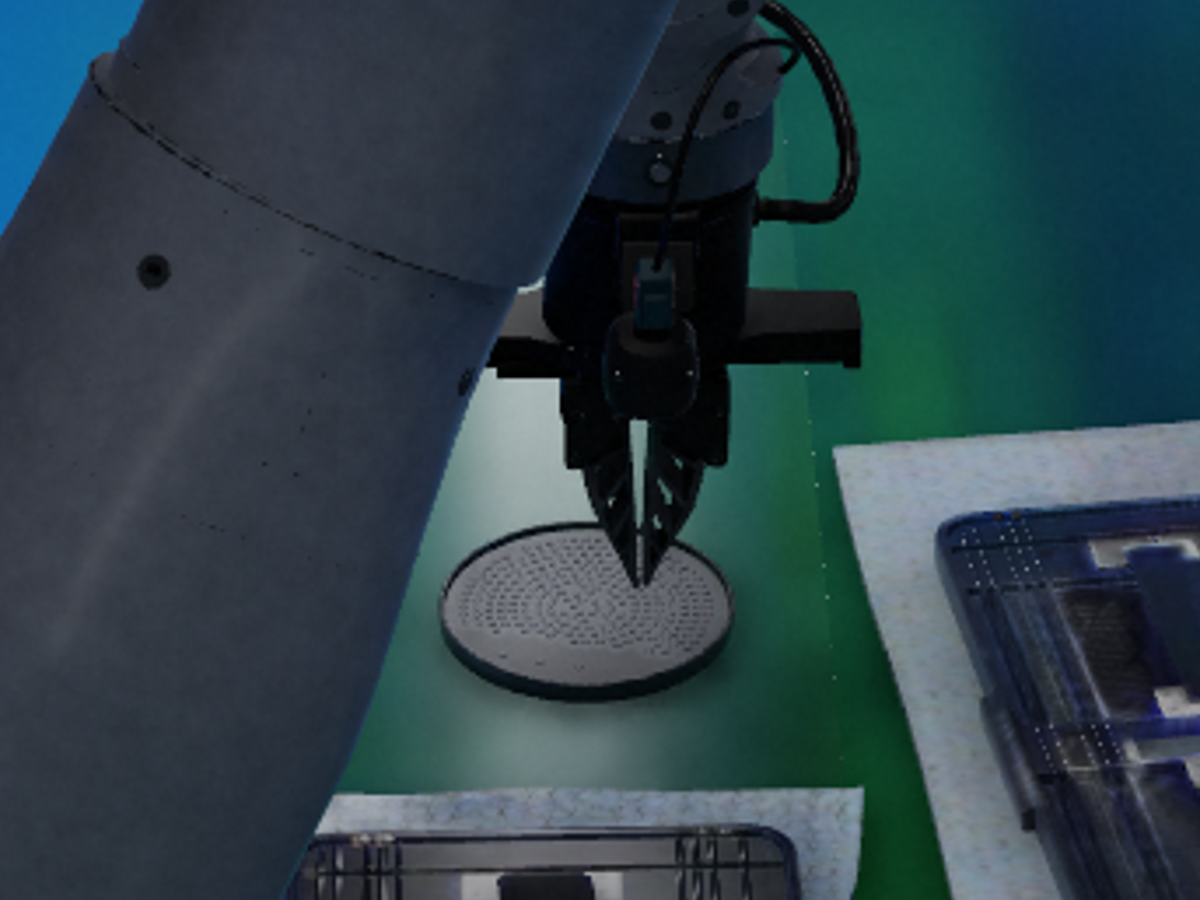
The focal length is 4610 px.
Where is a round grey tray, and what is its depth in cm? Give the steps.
Location: (582, 607)
Opposite edges: (437, 612), (734, 612)
Size in the image = 734 - 437 = 297 px
Actual size ~ 10.1 cm
Distance from the camera = focal length * actual size / size in the image = 4610 * 10.1 / 297 = 156.8 cm
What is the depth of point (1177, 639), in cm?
155.6
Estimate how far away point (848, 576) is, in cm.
161.2
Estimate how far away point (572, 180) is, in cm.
77.6
